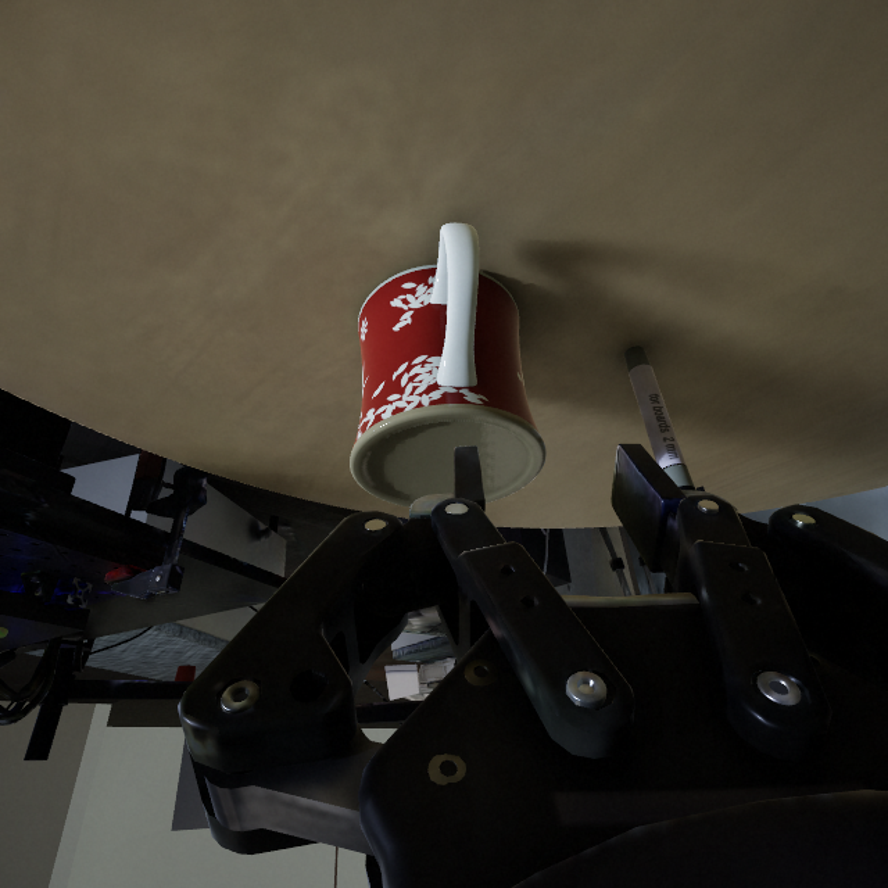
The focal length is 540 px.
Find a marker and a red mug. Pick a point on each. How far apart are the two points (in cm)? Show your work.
Marker: pixel (658, 412), depth ~ 30.2 cm
Red mug: pixel (465, 336), depth ~ 22.3 cm
Offset in the image plane ~ 11.5 cm
Depth offset = 30.2 - 22.3 = 7.9 cm
Total distance = sqrt(offset in the image plane**2 + depth offset**2) = sqrt(11.5**2 + 7.9**2) = 14.0 cm
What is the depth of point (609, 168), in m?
0.233
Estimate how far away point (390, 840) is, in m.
0.061
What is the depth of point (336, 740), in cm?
7.5
